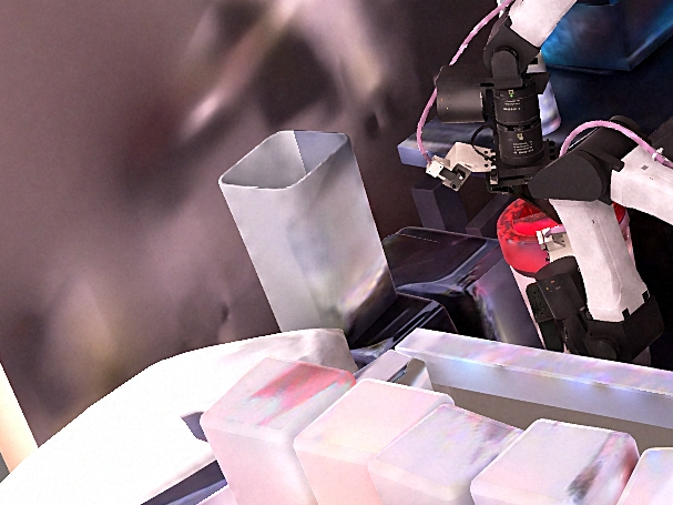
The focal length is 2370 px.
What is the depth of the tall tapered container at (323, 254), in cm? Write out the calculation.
True size ≈ 29.3 cm
Edges: (273, 134), (358, 337)
Size in the image = √((358 − 273)² + (337 − 134)²) = 220 px
Distance = focal length × true size ÷ size in the image = 2370 × 29.3 ÷ 220 = 315.6 cm
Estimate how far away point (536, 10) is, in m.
2.944
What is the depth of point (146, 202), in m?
3.401
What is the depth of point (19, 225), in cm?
323.8
